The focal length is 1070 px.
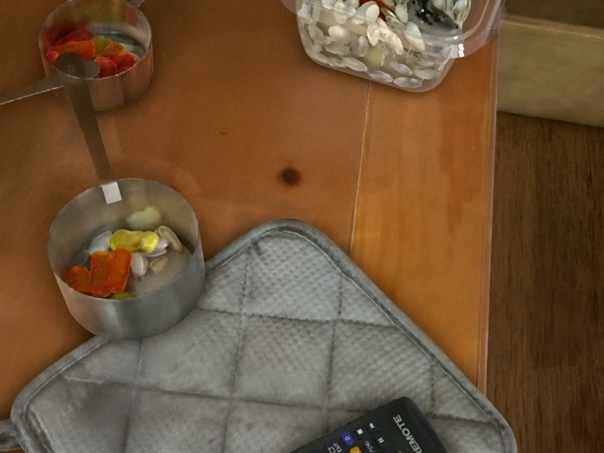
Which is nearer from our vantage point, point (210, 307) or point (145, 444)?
point (145, 444)

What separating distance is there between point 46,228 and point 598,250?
0.527 m

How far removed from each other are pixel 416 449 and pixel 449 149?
0.221m

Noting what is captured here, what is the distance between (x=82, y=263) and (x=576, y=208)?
0.524 m

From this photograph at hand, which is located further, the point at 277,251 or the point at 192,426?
the point at 277,251

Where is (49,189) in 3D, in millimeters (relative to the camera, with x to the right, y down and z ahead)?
(-155, -23, 657)

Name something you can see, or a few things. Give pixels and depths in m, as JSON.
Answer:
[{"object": "yellow jelly sweet", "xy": [141, 238], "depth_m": 0.625}, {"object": "clear container", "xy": [330, 43], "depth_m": 0.693}, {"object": "orange jelly sweet", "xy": [119, 256], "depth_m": 0.623}, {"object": "pumpkin seed", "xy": [176, 244], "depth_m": 0.633}, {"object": "largest metal measuring cup", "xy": [152, 317], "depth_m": 0.580}]

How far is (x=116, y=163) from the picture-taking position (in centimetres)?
67.1

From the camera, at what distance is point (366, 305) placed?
61.5cm

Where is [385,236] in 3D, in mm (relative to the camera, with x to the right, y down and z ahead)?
(51, 6, 655)

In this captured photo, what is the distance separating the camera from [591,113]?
3.360ft

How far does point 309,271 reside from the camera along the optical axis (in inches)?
24.49

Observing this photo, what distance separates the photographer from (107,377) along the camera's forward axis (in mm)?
582

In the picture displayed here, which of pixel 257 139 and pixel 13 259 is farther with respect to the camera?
pixel 257 139

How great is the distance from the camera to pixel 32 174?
2.172 ft

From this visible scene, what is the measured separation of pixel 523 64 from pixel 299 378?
499 millimetres

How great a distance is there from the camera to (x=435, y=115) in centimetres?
70.8

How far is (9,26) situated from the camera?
72.5 cm
